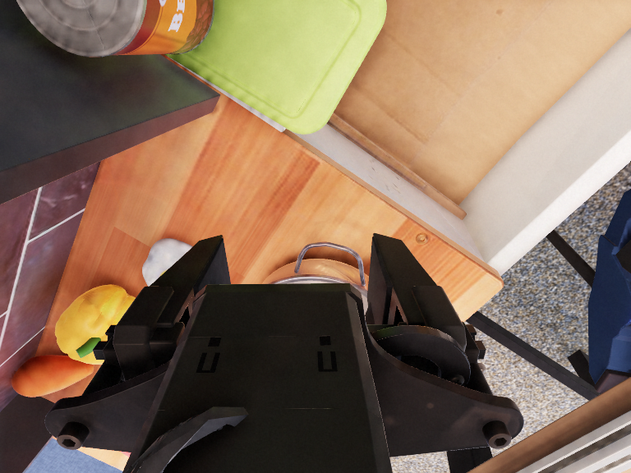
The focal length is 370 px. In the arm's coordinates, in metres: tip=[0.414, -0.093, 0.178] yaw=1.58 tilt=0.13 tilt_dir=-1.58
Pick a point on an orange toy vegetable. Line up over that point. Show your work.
Orange toy vegetable: at (45, 374)
Going straight down, the gripper lands at: (323, 192)
Offset right in the picture ≈ -0.211 m
Offset up in the picture ≈ -0.151 m
Picture right, in the arm's axes = (cos(yaw), sin(yaw)) = (cos(1.58), sin(1.58)) = (-0.009, 1.000)
Picture up, in the arm's axes = (-sin(yaw), cos(yaw)) = (-1.000, -0.009)
Move = offset right * picture right + offset up * picture up = -0.211 * (-0.009, 1.000) + (-0.151) * (-1.000, -0.009) = (0.153, -0.210) m
New position = tip + move = (0.414, -0.093) + (0.153, -0.210) = (0.567, -0.303) m
Distance to move = sqrt(0.153^2 + (-0.210)^2) = 0.260 m
Lined up already (within 0.02 m)? 0.260 >= 0.02, so no
